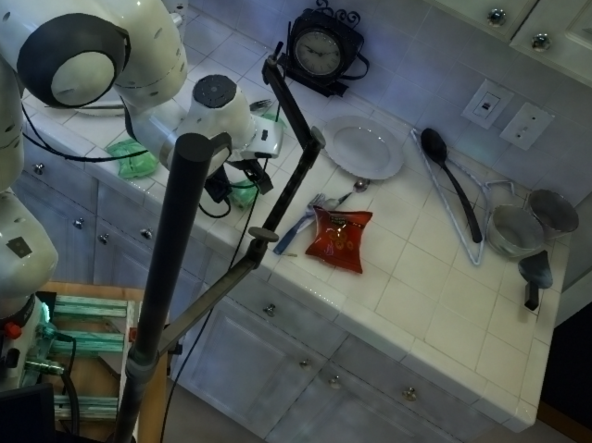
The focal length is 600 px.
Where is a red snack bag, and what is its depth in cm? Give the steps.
Pixel: (337, 228)
Opposite edges: (333, 265), (342, 211)
Size in pixels = √((342 − 333)² + (265 − 211)²) = 55 px
Actual size ≈ 11.8 cm
Depth = focal length × actual size / size in pixels = 600 × 11.8 / 55 = 128.7 cm
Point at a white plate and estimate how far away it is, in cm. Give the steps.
Pixel: (351, 133)
Opposite edges: (323, 127), (401, 166)
Size in pixels = √((401 − 323)² + (166 − 127)²) = 87 px
Actual size ≈ 21.3 cm
Depth = focal length × actual size / size in pixels = 600 × 21.3 / 87 = 146.9 cm
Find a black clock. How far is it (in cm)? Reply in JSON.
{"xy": [337, 43], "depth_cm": 145.9}
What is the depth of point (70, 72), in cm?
57.9
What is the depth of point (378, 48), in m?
1.487
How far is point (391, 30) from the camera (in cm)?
143.9
